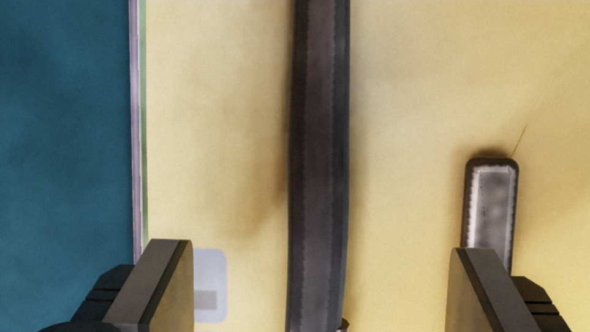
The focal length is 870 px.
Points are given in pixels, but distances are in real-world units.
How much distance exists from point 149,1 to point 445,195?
69 millimetres

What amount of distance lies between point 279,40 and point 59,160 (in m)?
0.051

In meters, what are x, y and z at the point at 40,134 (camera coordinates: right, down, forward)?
(-0.051, -0.006, 0.175)

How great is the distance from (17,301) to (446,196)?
3.63 inches

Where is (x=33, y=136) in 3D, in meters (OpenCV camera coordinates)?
(-0.053, -0.006, 0.175)

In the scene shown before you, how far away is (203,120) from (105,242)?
0.113 feet

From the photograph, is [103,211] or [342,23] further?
[103,211]

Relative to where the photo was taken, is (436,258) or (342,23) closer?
(342,23)

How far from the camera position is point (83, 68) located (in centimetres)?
17.1

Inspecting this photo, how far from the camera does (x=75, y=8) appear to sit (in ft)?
0.552

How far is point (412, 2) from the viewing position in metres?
0.163

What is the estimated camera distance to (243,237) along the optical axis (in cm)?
17.5

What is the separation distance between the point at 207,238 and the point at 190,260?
0.023 metres

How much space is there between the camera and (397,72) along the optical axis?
0.167m

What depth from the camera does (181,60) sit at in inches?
6.59

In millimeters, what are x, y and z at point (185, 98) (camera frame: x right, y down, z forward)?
(-21, -13, 169)

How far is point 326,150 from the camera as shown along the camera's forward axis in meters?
0.158

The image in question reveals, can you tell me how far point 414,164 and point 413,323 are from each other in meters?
0.034

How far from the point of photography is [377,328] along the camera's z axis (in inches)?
7.07

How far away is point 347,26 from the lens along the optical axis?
157mm
